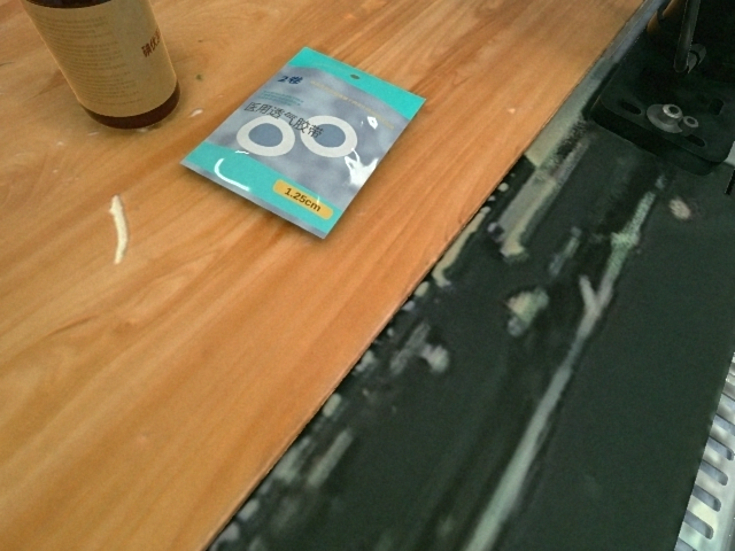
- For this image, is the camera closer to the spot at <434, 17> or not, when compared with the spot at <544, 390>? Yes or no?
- No.
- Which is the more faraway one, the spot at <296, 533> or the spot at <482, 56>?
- The spot at <482, 56> is deeper.
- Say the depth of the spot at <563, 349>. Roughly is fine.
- I'd estimate 17 cm.
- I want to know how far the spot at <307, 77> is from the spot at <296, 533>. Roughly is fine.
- 20 cm
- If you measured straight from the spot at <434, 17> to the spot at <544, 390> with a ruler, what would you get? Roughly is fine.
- Best guess: 23 cm.
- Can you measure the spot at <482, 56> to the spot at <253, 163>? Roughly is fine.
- approx 16 cm
